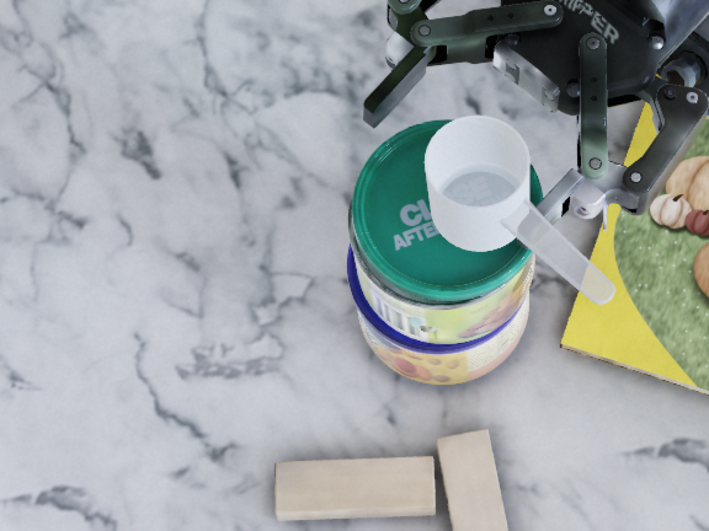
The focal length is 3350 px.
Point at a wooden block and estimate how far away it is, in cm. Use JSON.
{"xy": [467, 475], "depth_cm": 159.0}
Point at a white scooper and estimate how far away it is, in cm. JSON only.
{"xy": [469, 183], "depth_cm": 151.6}
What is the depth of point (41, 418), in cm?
162.0
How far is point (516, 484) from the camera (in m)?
1.604
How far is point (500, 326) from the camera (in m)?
1.562
